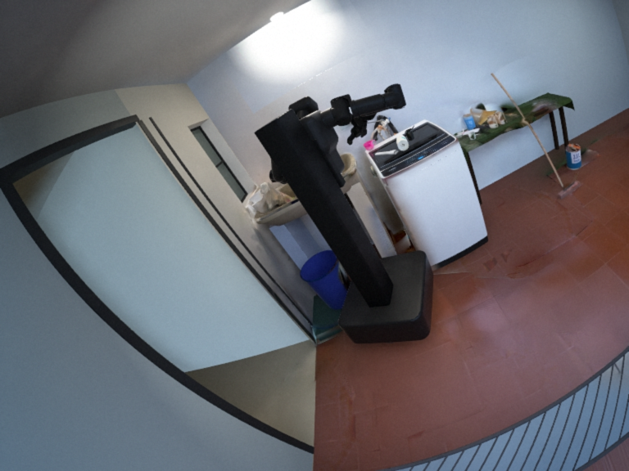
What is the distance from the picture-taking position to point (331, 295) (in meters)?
2.127

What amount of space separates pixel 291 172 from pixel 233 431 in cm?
123.1

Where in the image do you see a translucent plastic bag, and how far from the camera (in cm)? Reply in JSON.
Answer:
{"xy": [266, 204], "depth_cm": 205.6}

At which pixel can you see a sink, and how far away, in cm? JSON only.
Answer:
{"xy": [283, 212], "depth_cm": 204.9}

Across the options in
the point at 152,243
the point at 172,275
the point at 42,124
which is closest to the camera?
the point at 42,124

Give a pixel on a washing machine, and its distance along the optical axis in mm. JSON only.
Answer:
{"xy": [422, 140], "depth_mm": 1733}

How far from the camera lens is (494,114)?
6.342 feet

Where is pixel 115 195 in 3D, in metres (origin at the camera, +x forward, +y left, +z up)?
(1.574, 1.384, 0.282)

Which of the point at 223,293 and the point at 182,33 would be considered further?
the point at 223,293

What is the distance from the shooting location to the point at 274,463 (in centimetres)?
106.6

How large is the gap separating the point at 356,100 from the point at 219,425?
163.8cm

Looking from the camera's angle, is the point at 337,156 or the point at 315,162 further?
the point at 337,156

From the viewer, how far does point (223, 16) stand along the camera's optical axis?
121.6cm

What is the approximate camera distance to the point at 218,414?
975 millimetres

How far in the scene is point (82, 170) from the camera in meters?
1.470

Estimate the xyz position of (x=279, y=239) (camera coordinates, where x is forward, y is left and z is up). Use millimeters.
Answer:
(2318, 293, -38)

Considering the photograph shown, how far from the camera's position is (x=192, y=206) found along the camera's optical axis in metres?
1.614

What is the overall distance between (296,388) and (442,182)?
179.6 centimetres

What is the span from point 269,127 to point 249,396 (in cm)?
204.6

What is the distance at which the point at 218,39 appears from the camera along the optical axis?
1526 millimetres
